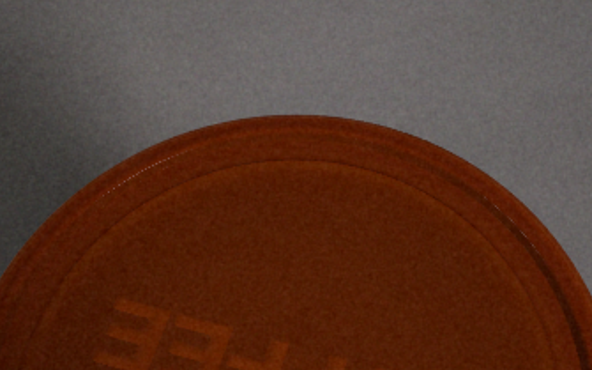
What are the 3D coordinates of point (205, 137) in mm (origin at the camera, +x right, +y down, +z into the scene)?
(-12, -6, 131)

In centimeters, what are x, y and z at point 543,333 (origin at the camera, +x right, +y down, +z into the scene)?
(2.9, 1.7, 11.6)

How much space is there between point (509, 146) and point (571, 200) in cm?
2.4

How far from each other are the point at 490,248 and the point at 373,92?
0.18 metres

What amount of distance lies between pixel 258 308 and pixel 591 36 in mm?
223

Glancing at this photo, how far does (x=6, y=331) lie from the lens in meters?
0.12

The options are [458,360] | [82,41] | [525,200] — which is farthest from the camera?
[82,41]

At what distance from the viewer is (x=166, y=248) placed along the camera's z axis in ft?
0.41

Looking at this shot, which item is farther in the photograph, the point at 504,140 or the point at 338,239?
the point at 504,140

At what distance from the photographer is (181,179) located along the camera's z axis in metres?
0.13

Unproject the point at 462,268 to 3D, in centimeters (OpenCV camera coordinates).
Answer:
(2.0, 1.0, 12.1)

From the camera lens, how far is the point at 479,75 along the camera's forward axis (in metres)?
0.31

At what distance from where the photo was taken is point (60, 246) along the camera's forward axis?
125mm

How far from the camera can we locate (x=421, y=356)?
0.12m

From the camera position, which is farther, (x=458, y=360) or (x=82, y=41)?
(x=82, y=41)

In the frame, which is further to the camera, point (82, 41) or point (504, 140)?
point (82, 41)

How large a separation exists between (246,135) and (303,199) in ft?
0.04

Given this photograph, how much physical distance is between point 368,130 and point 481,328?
3.0 cm

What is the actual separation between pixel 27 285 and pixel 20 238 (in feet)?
0.55

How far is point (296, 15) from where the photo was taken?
321 mm

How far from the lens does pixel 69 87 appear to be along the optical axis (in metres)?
0.31

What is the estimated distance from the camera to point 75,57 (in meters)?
0.32

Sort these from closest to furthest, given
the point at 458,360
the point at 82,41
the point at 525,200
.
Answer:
the point at 458,360, the point at 525,200, the point at 82,41
